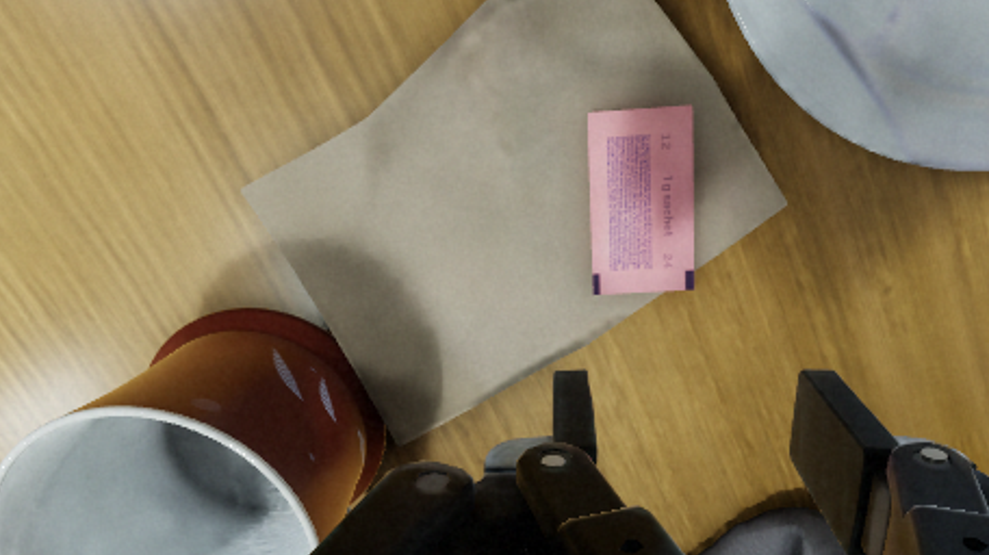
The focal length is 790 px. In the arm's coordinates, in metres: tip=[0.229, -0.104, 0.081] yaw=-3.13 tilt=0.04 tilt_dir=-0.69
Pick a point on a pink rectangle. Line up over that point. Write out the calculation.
Pink rectangle: pixel (645, 224)
Going straight down, the gripper lands at: (643, 277)
Gap right in the picture ≈ -0.001 m
Gap up in the picture ≈ 0.018 m
Picture right, in the arm's axes = (cos(yaw), sin(yaw)) = (cos(-3.13), sin(-3.13)) = (-1.000, -0.012)
Picture up, in the arm's axes = (-sin(yaw), cos(yaw)) = (0.012, -1.000)
Move = gap right · picture right + gap up · picture up = -0.001 · (-1.000, -0.012) + 0.018 · (0.012, -1.000) = (0.001, -0.018) m
New position = tip + move = (0.229, -0.104) + (0.001, -0.018) = (0.230, -0.122) m
Length of the move = √(0.001² + (-0.018)²) = 0.018 m
Lined up before the move (within 0.02 m)? 0.018 < 0.02, so yes
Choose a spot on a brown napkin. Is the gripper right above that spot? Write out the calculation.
Brown napkin: pixel (491, 233)
Going straight down, the gripper lands at: (643, 277)
Gap right in the picture ≈ -0.053 m
Gap up in the picture ≈ 0.015 m
Picture right, in the arm's axes = (cos(yaw), sin(yaw)) = (cos(-3.13), sin(-3.13)) = (-1.000, -0.012)
Picture up, in the arm's axes = (-sin(yaw), cos(yaw)) = (0.012, -1.000)
Move = gap right · picture right + gap up · picture up = -0.053 · (-1.000, -0.012) + 0.015 · (0.012, -1.000) = (0.053, -0.014) m
New position = tip + move = (0.229, -0.104) + (0.053, -0.014) = (0.282, -0.118) m
Length of the move = √(0.053² + (-0.014)²) = 0.055 m
Lined up (within 0.02 m)? 0.055 ≥ 0.02, so no
